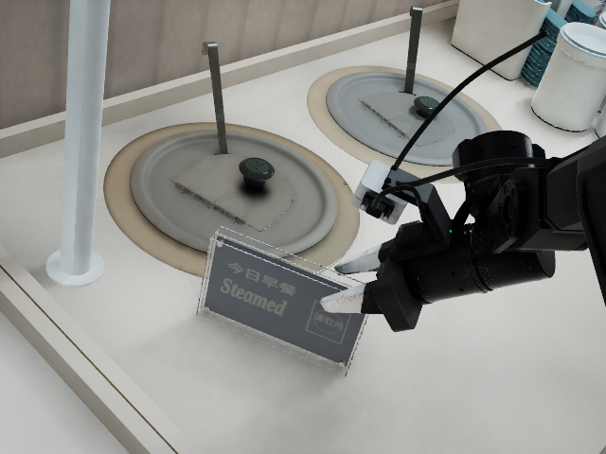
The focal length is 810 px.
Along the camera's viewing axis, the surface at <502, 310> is 916 millimeters out.
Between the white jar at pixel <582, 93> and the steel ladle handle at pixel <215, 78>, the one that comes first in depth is the steel ladle handle.
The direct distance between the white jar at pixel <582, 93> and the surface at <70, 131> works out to 826 millimeters.
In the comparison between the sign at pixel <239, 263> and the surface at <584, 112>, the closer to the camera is the sign at pixel <239, 263>.
